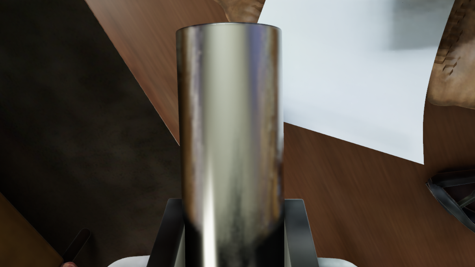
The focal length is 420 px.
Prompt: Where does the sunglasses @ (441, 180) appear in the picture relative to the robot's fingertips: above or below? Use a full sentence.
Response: The sunglasses @ (441, 180) appears above the robot's fingertips in the picture.

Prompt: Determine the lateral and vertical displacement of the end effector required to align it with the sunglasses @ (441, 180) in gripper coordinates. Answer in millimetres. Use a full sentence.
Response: To center the sunglasses @ (441, 180) on the tool axis, the gripper moves 120mm to the right and 40mm down.

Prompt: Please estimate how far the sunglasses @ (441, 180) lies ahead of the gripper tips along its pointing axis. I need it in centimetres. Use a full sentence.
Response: Only counting the approach direction, the sunglasses @ (441, 180) is forward of the fingertip plane by 10cm.

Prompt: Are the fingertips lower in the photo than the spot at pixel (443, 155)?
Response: Yes.

